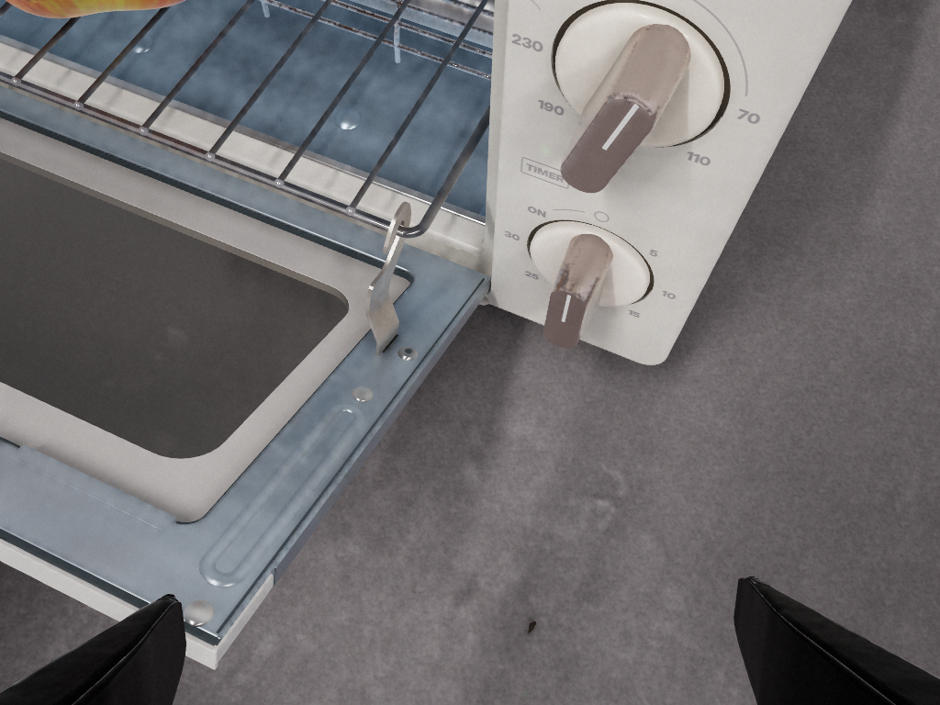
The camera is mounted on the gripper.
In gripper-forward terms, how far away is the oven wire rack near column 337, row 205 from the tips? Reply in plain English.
0.129 metres along the approach axis.
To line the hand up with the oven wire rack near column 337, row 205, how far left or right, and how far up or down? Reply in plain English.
I'd say 0.037 metres to the left and 0.048 metres up.
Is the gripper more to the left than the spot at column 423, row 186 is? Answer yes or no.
No.
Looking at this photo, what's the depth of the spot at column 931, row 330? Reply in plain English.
That's 0.321 metres.
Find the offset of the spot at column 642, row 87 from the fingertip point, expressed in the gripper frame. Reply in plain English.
0.032 metres to the right, 0.077 metres up and 0.057 metres forward to get there.
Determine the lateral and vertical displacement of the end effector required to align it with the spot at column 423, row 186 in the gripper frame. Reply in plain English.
To line the gripper up with the spot at column 423, row 186 in its own frame, it should move 0.016 metres to the left and 0.045 metres up.
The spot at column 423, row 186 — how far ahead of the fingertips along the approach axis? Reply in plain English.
The spot at column 423, row 186 is 0.221 metres ahead.
